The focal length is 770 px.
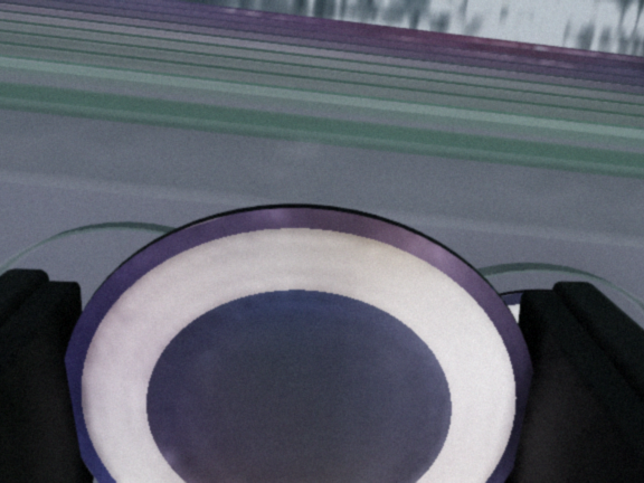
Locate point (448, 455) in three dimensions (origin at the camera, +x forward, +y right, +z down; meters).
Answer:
(0.074, 0.012, 0.021)

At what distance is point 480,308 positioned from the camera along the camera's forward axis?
66 mm

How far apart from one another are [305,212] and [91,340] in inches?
0.90

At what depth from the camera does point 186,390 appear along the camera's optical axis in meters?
0.071

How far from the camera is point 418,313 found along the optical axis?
0.066 meters

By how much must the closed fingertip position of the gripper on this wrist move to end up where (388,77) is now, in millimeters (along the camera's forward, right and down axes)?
(54, 13, -42)

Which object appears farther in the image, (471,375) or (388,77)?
(388,77)

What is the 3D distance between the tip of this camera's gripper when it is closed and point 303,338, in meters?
0.011

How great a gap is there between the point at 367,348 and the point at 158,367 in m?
0.019

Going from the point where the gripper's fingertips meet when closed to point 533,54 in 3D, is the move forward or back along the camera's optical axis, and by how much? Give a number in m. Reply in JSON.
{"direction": "forward", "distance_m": 0.091}

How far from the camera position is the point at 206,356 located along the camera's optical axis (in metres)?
0.069

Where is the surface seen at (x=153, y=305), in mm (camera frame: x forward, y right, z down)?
(66, -14, 5)

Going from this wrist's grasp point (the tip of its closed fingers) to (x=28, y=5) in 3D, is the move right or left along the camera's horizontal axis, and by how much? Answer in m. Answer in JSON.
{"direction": "left", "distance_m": 0.054}

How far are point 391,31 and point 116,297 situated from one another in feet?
0.410

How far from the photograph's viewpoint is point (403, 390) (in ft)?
0.231

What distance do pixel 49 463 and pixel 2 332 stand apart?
0.042 ft

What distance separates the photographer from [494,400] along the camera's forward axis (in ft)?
0.232

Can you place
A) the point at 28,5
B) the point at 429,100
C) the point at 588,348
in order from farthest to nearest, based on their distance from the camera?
the point at 28,5 → the point at 429,100 → the point at 588,348

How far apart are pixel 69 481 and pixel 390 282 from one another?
0.035 m

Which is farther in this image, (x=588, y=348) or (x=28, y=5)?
(x=28, y=5)

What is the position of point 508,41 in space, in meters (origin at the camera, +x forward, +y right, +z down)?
(0.176, 0.042, -0.046)

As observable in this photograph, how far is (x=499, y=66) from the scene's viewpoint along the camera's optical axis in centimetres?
15.4

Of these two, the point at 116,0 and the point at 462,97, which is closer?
the point at 462,97

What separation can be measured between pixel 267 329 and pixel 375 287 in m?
0.010

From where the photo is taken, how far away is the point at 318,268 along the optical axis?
0.210 feet

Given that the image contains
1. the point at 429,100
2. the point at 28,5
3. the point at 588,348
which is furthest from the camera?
the point at 28,5

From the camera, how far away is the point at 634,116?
0.412 feet
